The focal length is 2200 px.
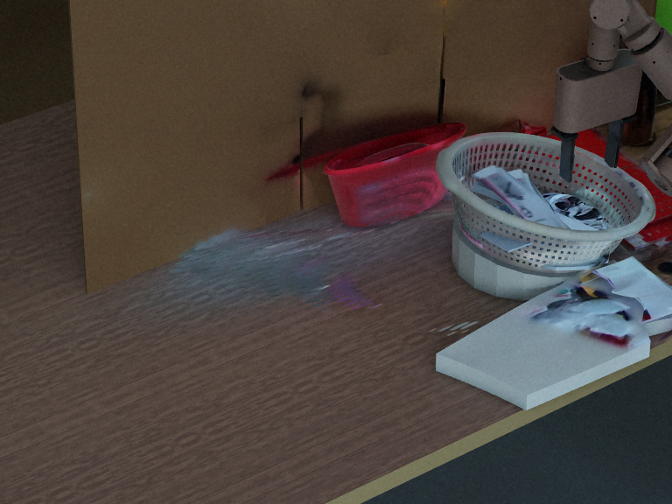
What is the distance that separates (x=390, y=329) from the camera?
344.0 centimetres

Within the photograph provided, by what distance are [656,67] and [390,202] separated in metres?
0.562

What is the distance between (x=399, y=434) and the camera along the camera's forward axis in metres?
3.220

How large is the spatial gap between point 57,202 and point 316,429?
767mm

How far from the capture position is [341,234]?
12.024 ft

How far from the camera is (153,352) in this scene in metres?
3.393

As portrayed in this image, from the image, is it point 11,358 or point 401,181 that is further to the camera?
point 401,181

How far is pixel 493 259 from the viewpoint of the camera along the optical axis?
349.1 centimetres

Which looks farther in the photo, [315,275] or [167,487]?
[315,275]

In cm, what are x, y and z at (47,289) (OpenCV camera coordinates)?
(-46.3, 6.0, 353.7)

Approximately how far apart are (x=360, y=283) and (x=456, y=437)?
42.1cm

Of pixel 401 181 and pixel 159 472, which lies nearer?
pixel 159 472

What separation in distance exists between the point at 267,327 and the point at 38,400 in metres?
0.385

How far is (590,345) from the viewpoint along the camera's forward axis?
335.1 cm

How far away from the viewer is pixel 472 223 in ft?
11.382

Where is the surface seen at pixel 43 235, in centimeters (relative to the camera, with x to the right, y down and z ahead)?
(-48.7, -2.7, 366.7)

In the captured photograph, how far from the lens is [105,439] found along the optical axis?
321.4 cm
